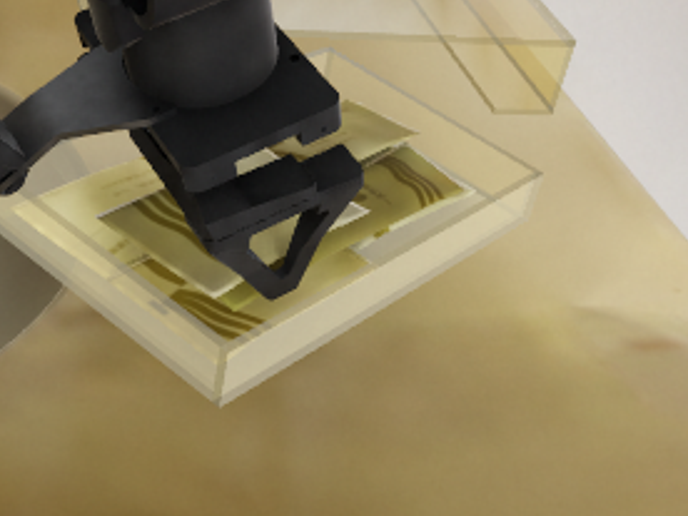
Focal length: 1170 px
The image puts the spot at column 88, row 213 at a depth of 54 centimeters.
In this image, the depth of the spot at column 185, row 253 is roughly 50 centimeters.
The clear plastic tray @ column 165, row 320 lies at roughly 48 centimeters from the camera.
